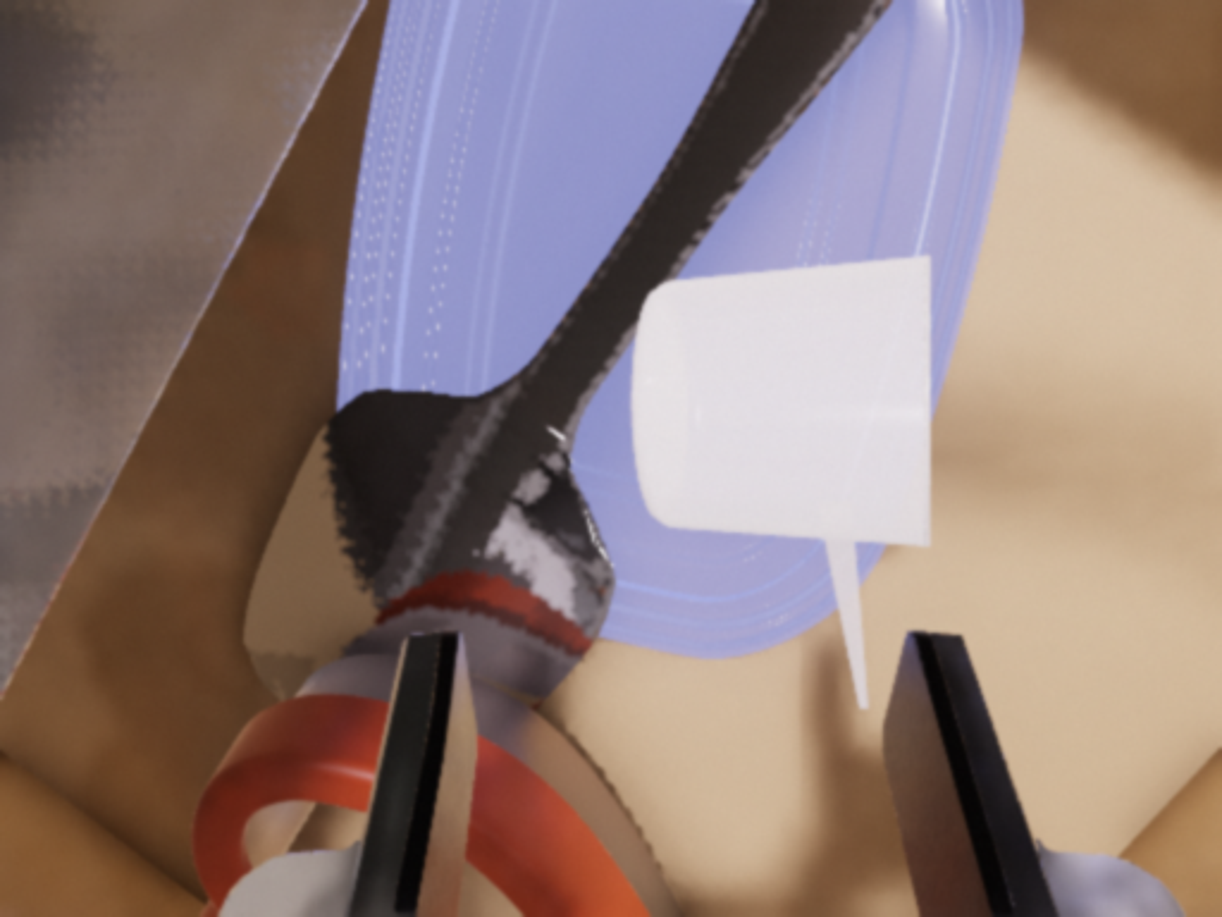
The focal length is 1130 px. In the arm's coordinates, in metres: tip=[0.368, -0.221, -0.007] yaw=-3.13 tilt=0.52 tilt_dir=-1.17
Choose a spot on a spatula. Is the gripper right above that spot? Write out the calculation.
Spatula: pixel (395, 514)
Going straight down, the gripper lands at: (734, 532)
Gap right in the image ≈ -0.070 m
Gap up in the image ≈ -0.004 m
Image right, in the arm's axes = (cos(yaw), sin(yaw)) = (cos(-3.13), sin(-3.13)) = (-1.000, -0.012)
Image up, in the arm's axes = (-sin(yaw), cos(yaw)) = (0.012, -1.000)
Move = gap right · image right + gap up · image up = -0.070 · (-1.000, -0.012) + (-0.004) · (0.012, -1.000) = (0.070, 0.005) m
Goal = tip + move = (0.368, -0.221) + (0.070, 0.005) = (0.438, -0.216) m
Distance to move = √(0.070² + 0.005²) = 0.070 m
Lined up (within 0.02 m)? 0.070 ≥ 0.02, so no
